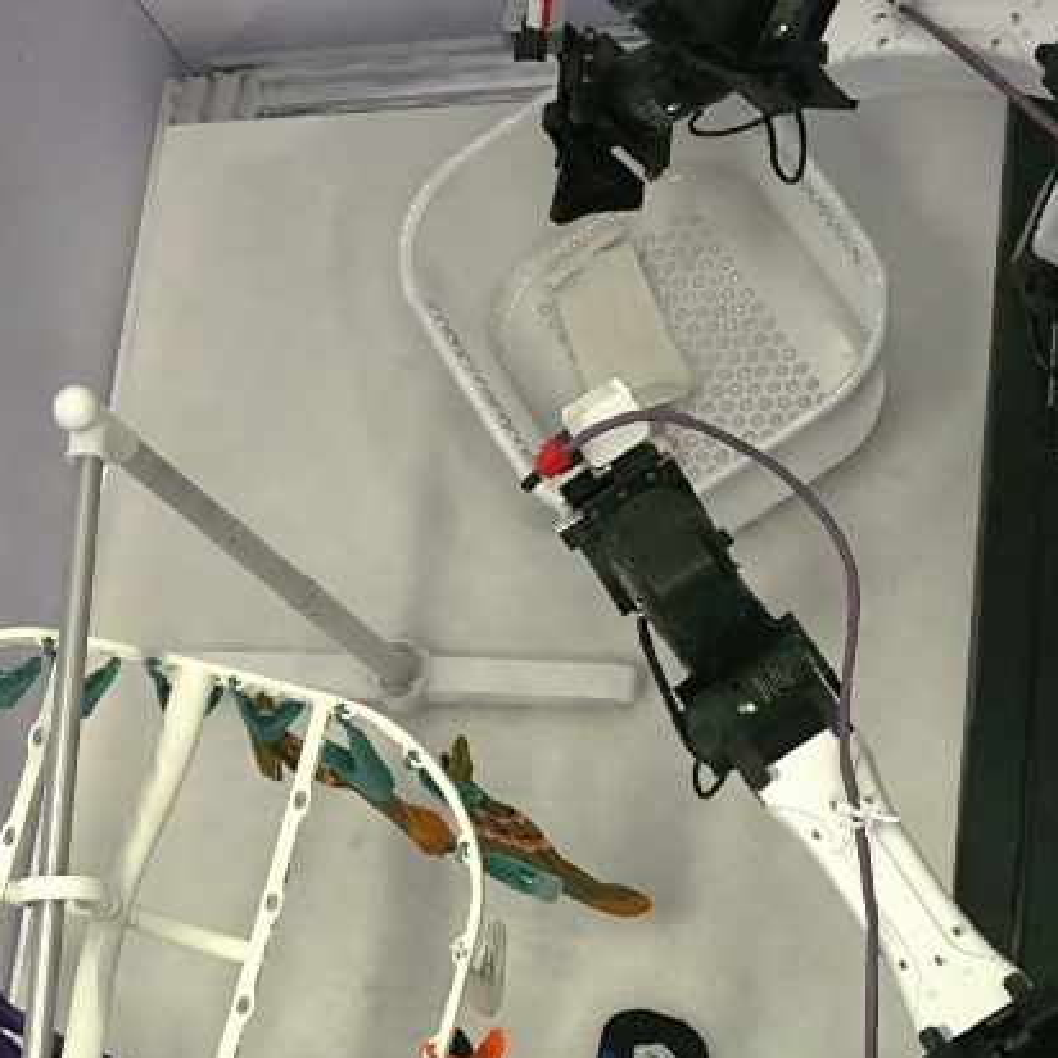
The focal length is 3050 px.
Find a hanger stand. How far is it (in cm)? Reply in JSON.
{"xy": [545, 684], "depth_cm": 222.8}
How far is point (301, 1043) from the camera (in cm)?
221.6
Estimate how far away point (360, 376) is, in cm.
240.1
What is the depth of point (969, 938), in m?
1.590
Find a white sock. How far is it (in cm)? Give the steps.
Pixel: (584, 291)
Edge pixels: (570, 344), (659, 305)
Apparent size = √((659 − 570)² + (344 − 305)²) = 97 px
True size ≈ 7.4 cm
Depth = focal length × true size / apparent size = 3050 × 7.4 / 97 = 232.7 cm
